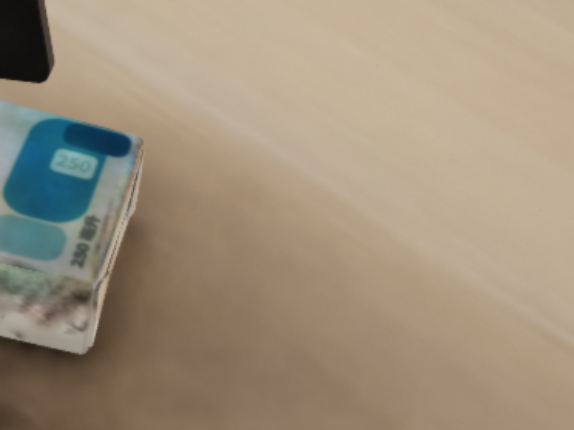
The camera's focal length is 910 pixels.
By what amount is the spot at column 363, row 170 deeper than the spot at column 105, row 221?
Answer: 9.8 centimetres
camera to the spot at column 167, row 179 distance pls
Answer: 33.7 centimetres
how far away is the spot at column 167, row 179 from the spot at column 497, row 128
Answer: 15.5 centimetres
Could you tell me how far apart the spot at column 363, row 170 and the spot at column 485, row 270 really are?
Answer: 6.3 centimetres
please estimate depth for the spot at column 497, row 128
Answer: 40.3 centimetres
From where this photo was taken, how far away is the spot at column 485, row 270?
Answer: 34.4 centimetres
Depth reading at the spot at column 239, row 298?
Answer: 30.9 centimetres
